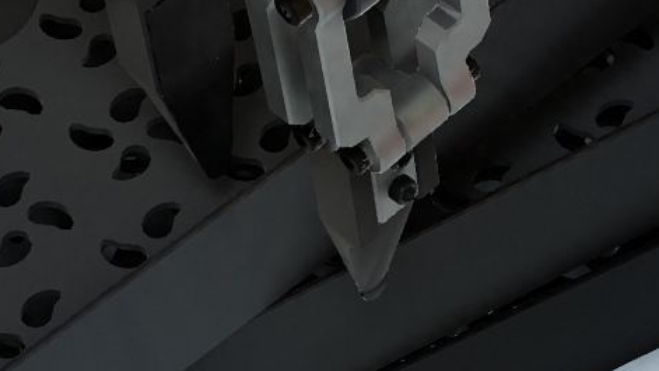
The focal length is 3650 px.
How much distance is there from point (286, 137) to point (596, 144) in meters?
0.081

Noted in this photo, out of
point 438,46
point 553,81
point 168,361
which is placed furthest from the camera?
point 553,81

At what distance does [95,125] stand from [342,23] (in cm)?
16.0

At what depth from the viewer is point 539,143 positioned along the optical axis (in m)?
0.788

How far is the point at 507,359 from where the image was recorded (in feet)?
2.529

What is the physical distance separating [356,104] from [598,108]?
0.192 metres

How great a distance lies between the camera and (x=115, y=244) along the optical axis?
0.726 meters

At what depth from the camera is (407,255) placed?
72.9 centimetres

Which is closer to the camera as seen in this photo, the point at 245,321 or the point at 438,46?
the point at 438,46

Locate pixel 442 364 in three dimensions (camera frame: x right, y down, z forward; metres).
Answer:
(0.024, 0.037, 0.759)

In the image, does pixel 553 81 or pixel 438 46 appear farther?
pixel 553 81

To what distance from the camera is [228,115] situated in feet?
2.315

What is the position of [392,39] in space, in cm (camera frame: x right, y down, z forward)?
(1.1, -2.5, 63.1)

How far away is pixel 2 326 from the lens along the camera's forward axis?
0.712m

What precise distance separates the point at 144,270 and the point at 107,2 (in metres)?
0.050

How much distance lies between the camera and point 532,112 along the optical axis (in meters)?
0.794

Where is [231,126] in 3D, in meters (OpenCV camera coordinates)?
(-0.019, -0.011, 0.709)

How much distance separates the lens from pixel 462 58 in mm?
626

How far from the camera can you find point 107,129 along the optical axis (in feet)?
2.443

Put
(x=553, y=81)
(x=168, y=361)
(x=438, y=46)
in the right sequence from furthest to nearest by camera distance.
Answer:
(x=553, y=81)
(x=168, y=361)
(x=438, y=46)

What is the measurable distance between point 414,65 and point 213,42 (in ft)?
0.204

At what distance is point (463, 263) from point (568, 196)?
0.026 metres
